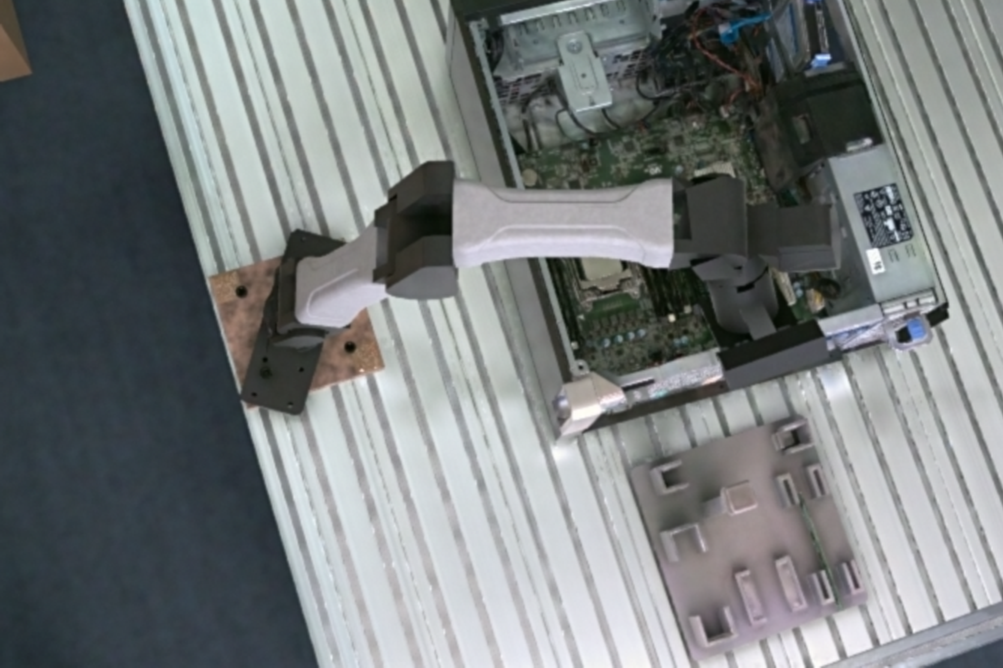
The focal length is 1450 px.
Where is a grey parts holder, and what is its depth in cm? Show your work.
Position in the image: (754, 479)
Opposite edges: (717, 441), (781, 631)
Size in the image = sqrt((781 - 717)^2 + (631 - 441)^2) = 200 px
Physical size: about 21.8 cm
Depth = focal length * physical size / size in the image = 1450 * 21.8 / 200 = 158.1 cm
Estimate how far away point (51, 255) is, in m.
2.411
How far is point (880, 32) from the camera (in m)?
1.758
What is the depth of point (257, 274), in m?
1.593
